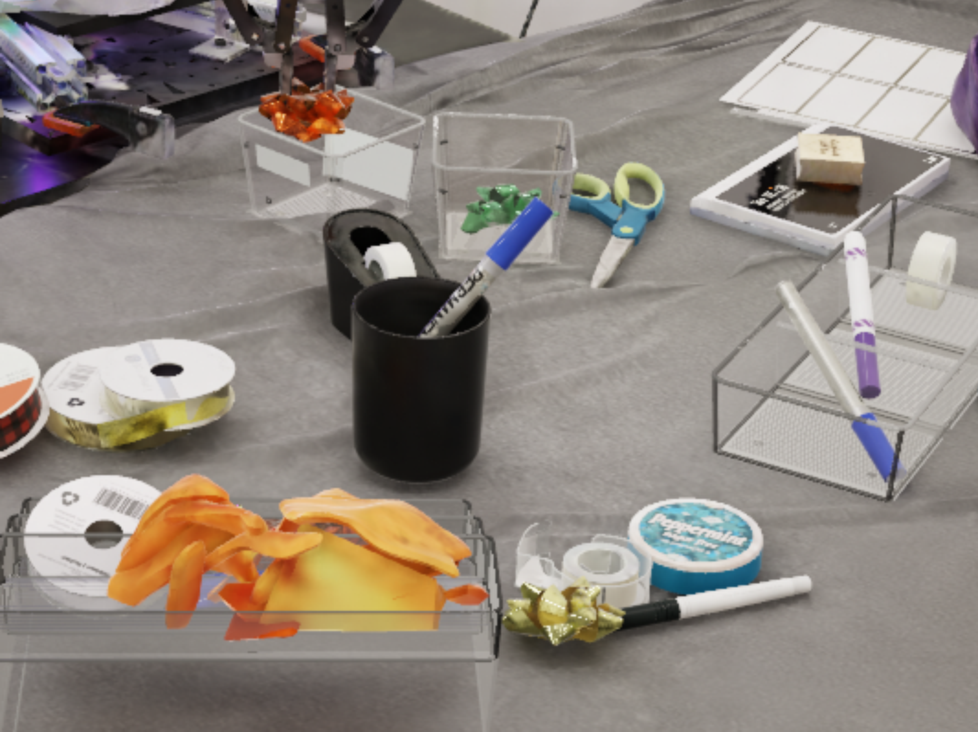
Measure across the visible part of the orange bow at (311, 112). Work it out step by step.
Real span: about 5.8 cm
Edges: (260, 99), (342, 120)
Span in pixels = sqrt((342 - 260)^2 + (120 - 99)^2) = 85 px
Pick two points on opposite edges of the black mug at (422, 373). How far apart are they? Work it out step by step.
Real span: about 12.8 cm
Edges: (422, 277), (422, 484)
Span in pixels = 484 - 277 = 207 px
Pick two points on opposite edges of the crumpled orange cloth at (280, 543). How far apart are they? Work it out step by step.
Real span: about 16.8 cm
Edges: (127, 543), (464, 543)
Span in pixels = 464 - 127 = 337 px
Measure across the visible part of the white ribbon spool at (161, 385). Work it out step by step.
Real span: about 8.5 cm
Edges: (99, 400), (234, 368)
Span in pixels = sqrt((234 - 99)^2 + (400 - 368)^2) = 139 px
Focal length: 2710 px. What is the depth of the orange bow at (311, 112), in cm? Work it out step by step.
Depth = focal length * real span / span in pixels = 2710 * 5.8 / 85 = 184.9 cm
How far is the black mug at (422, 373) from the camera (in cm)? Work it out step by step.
Depth = focal length * real span / span in pixels = 2710 * 12.8 / 207 = 167.6 cm
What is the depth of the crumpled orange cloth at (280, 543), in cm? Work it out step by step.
Depth = focal length * real span / span in pixels = 2710 * 16.8 / 337 = 135.1 cm
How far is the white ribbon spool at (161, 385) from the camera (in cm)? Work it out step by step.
Depth = focal length * real span / span in pixels = 2710 * 8.5 / 139 = 165.7 cm
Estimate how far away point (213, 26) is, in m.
2.229
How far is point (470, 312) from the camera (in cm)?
164.9
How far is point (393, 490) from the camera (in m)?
1.634
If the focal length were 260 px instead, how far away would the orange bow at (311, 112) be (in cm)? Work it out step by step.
Depth = focal length * real span / span in pixels = 260 * 5.8 / 85 = 17.7 cm
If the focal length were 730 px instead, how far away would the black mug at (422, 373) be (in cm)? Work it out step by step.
Depth = focal length * real span / span in pixels = 730 * 12.8 / 207 = 45.1 cm
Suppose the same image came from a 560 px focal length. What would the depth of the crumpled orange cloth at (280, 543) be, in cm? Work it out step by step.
Depth = focal length * real span / span in pixels = 560 * 16.8 / 337 = 27.9 cm
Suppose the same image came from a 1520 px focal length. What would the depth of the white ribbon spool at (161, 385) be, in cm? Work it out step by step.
Depth = focal length * real span / span in pixels = 1520 * 8.5 / 139 = 92.9 cm
